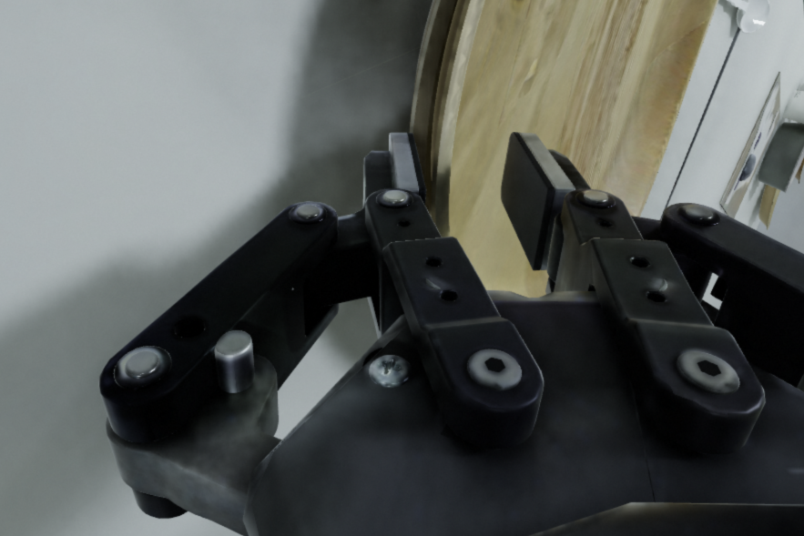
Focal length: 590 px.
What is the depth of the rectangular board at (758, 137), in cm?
94.9
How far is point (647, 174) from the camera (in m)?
0.336
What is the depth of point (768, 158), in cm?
115.2
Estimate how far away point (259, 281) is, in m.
0.099
